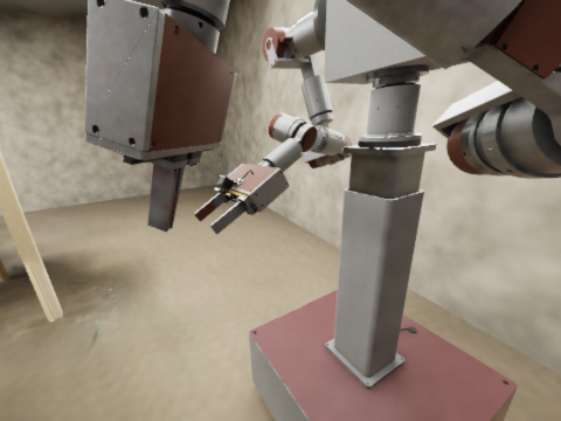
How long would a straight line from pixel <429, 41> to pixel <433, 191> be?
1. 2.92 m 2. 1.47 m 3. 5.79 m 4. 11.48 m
2
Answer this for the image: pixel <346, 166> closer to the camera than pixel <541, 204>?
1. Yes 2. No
2
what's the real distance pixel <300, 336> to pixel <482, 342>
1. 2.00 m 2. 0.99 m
2
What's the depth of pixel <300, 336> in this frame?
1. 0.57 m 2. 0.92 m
2
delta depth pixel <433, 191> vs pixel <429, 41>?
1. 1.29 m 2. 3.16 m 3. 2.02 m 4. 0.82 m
1
